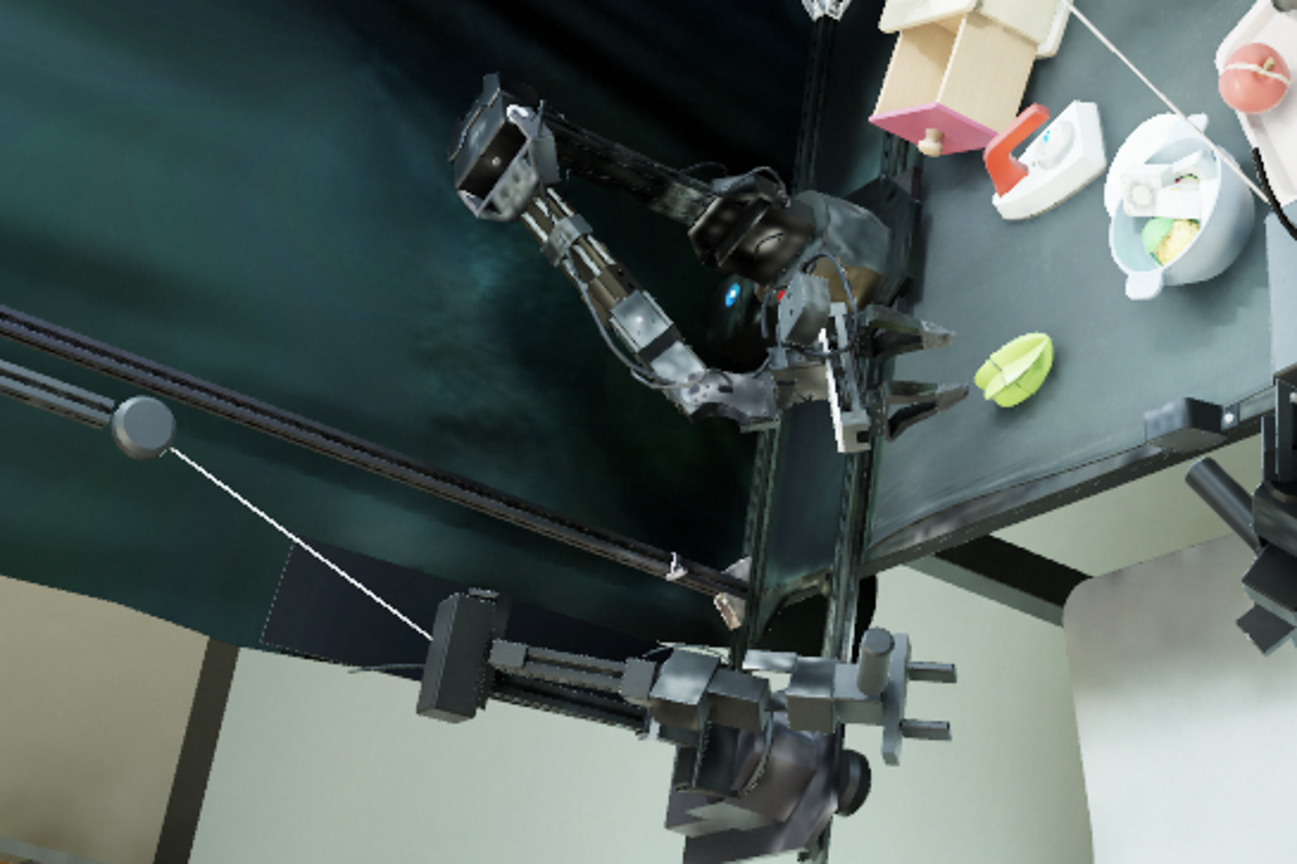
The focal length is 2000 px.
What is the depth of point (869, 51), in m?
2.216
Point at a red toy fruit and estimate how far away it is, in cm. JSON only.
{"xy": [1264, 55], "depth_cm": 155.7}
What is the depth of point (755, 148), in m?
2.214
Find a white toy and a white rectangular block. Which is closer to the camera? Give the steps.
White toy: at (1038, 170), depth: about 180.3 cm
White rectangular block: at (1136, 179), depth: about 160.5 cm
Depths: 160.5 < 180.3
Closer: white rectangular block
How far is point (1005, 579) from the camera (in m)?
2.123
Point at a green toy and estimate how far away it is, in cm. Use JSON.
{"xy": [1031, 358], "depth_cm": 171.5}
